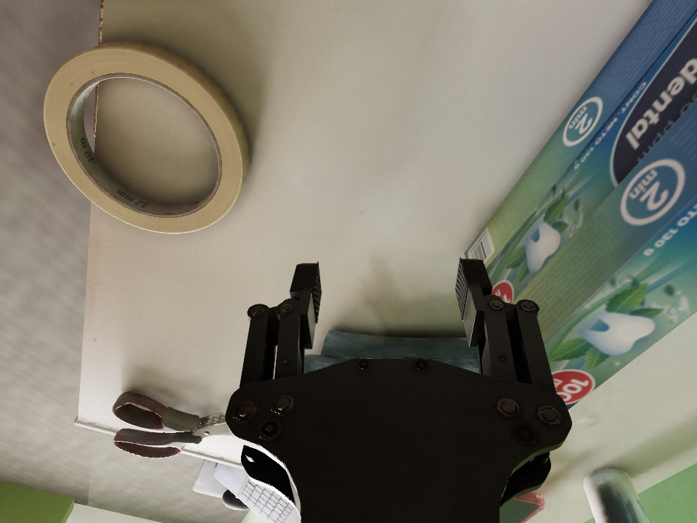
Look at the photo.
1. Is the separation between the cream masking tape roll @ (x=69, y=104) and the camera under 10 centimetres? Answer yes or no.
No
2. Give the depth of the blue green toothpaste box @ (x=629, y=53) relative to the camera. In centimeters, please. Roughly is fine. Write numbers in words.
Nineteen centimetres
3. camera to the scissors @ (x=170, y=428) distance pls
In centimeters, please. Roughly is fine. Write numbers in words.
Thirty-nine centimetres
4. Which is closer: pixel (x=434, y=394), pixel (x=637, y=290)?
Pixel (x=434, y=394)
5. As seen in the photo, which lies farther from the camera: pixel (x=55, y=252) or pixel (x=494, y=471)?
Pixel (x=55, y=252)
6. how far is it the cream masking tape roll @ (x=69, y=104) to the blue green toothpaste box @ (x=629, y=53)
In centimeters, please. Roughly is fine. Write numbers in words.
Twenty-seven centimetres
7. Quick one: depth of pixel (x=81, y=111)? In centimeters, please. Roughly is fine. Write numbers in words.
Twenty-four centimetres
